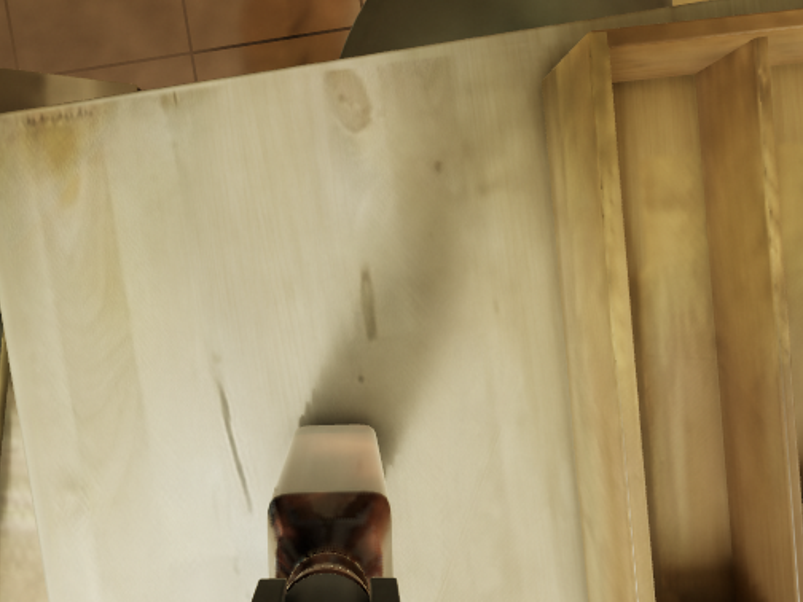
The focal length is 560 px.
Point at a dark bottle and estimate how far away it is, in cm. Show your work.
Position in the image: (343, 537)
Edges: (268, 511), (390, 511)
Span in pixels = 390 - 268 = 122 px
True span ≈ 3.8 cm
Depth = focal length * true span / span in pixels = 560 * 3.8 / 122 = 17.4 cm
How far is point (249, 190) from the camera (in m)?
0.264
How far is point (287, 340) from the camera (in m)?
0.267
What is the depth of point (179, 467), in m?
0.269
